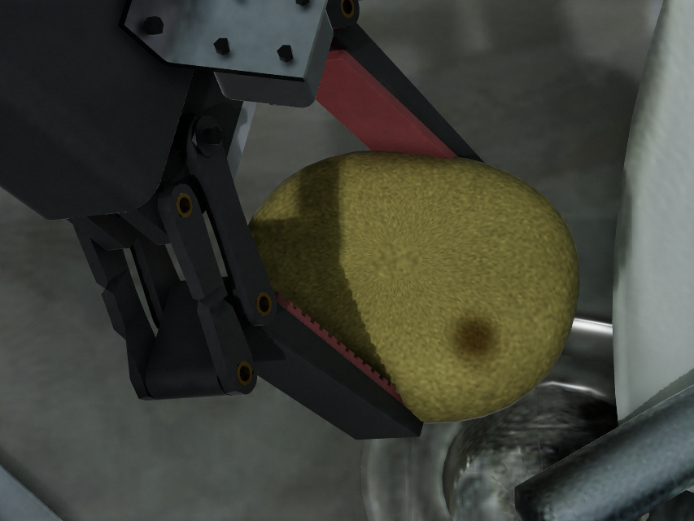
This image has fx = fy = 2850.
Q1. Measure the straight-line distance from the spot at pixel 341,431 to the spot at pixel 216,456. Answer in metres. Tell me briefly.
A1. Straight line: 0.040 m.

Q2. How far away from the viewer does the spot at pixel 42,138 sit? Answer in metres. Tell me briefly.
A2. 0.661 m.

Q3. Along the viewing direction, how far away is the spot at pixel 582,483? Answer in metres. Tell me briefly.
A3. 0.805 m or so.

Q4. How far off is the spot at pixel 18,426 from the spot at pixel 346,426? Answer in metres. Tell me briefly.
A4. I'd say 0.150 m.

